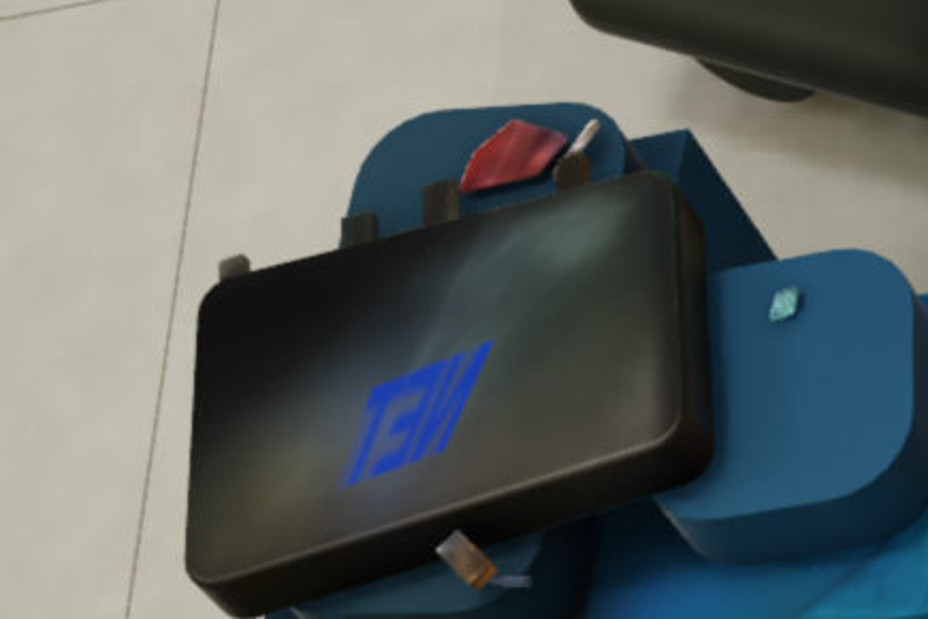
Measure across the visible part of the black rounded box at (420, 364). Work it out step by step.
True size ≈ 22.2 cm
Opposite edges: (194, 392), (710, 330)
Size in pixels = √((710 - 194)² + (392 - 330)²) = 520 px
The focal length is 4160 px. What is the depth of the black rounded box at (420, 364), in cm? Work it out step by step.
Distance = focal length · true size / size in pixels = 4160 · 22.2 / 520 = 177.6 cm
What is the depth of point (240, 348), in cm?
171.6
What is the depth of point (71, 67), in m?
2.367
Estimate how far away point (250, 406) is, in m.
1.698
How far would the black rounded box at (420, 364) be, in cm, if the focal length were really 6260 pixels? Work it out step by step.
Distance = focal length · true size / size in pixels = 6260 · 22.2 / 520 = 267.3 cm
